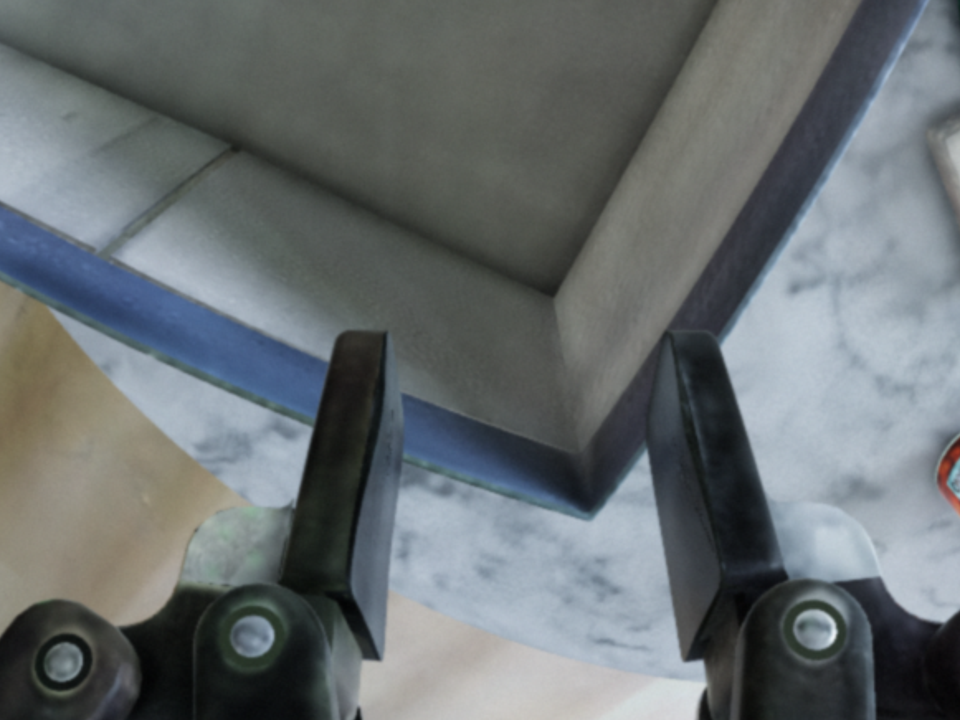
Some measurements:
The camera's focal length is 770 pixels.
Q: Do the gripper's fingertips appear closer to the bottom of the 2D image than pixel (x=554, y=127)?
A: yes
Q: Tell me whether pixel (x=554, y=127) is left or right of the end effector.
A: right
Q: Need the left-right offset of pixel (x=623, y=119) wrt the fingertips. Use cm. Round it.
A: right: 4
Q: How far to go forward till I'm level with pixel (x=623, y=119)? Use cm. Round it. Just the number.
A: 14
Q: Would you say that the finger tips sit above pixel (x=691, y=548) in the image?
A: yes
